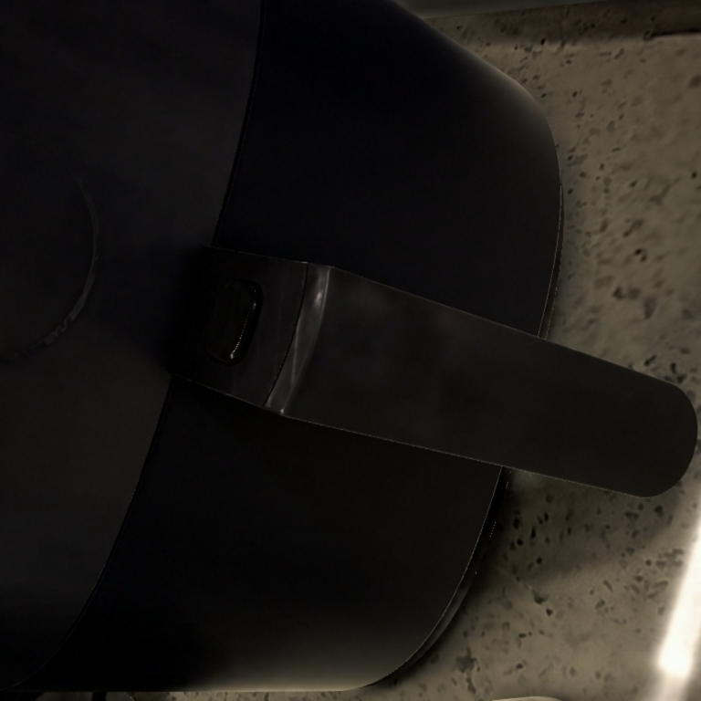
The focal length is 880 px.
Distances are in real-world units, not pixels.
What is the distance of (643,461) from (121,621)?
145 millimetres

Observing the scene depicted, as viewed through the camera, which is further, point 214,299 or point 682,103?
point 682,103

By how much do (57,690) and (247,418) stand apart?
100 millimetres

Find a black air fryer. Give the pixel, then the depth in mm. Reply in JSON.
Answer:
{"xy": [382, 357], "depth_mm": 190}

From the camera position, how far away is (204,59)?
0.694 ft

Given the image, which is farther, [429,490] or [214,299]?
[429,490]

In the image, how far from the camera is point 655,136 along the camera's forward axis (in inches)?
12.46

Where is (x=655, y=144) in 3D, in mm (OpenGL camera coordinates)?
(110, 74, -316)

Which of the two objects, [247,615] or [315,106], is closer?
[315,106]

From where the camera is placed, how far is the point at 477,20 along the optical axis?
391 mm

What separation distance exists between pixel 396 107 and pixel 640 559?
164mm

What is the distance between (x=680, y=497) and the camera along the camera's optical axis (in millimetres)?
282

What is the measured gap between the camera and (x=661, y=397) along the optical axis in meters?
0.239

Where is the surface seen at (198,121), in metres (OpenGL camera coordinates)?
(-0.037, 0.055, -0.211)

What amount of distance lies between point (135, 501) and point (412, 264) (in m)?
0.107

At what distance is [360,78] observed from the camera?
9.79 inches

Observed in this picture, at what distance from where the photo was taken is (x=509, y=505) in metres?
0.325

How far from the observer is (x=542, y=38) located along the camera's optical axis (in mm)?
363
